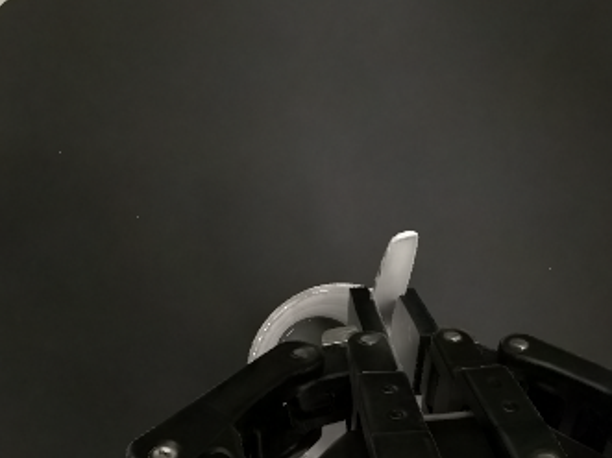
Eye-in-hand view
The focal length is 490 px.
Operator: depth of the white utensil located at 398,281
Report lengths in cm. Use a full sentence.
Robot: The distance from the camera to the white utensil located at 398,281 is 15.7 cm.
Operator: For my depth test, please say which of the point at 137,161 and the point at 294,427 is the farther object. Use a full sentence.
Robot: Comparing how far the point at 137,161 and the point at 294,427 are from the camera, the farther is the point at 137,161.
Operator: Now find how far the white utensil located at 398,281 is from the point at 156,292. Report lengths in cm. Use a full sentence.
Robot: The point at 156,292 and the white utensil located at 398,281 sit about 23.0 cm from each other.
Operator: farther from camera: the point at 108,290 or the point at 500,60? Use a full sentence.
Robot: Of the pair the point at 108,290 and the point at 500,60, the one farther out is the point at 500,60.
